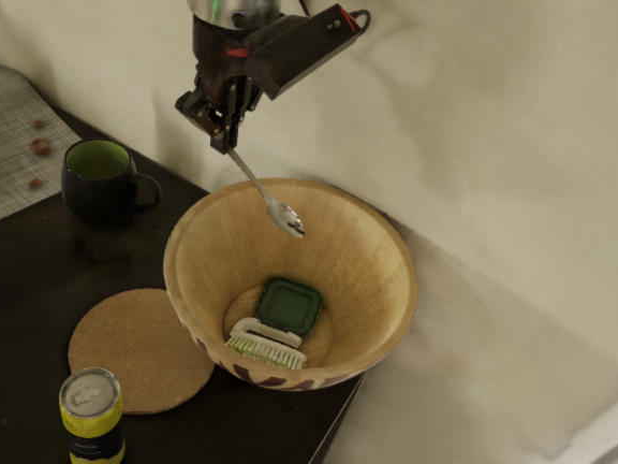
So which is further, the cup located at (102, 165) or the spoon located at (278, 214)?
cup

So which is further, the point at (289, 75) or the point at (358, 223)?
point at (358, 223)

So which is further, the point at (185, 127) or the point at (600, 220)?
point at (185, 127)

So which is further, the point at (188, 422) or the point at (143, 45)?
point at (143, 45)

